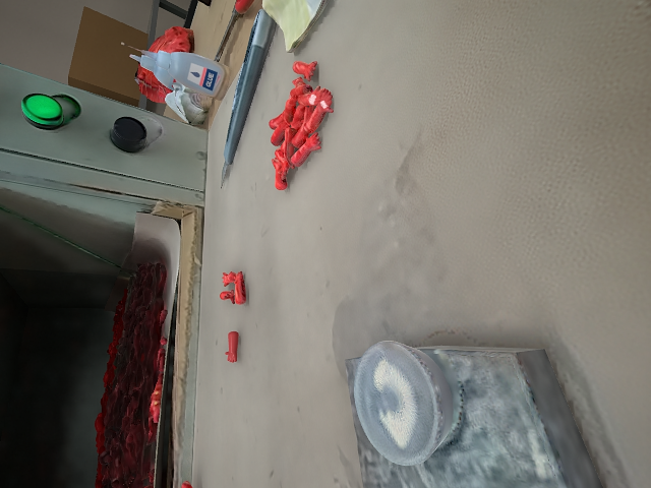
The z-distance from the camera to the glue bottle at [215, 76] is 13 inches.
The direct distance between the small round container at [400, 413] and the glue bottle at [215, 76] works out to 14 inches.
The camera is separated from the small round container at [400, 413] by 3 inches.
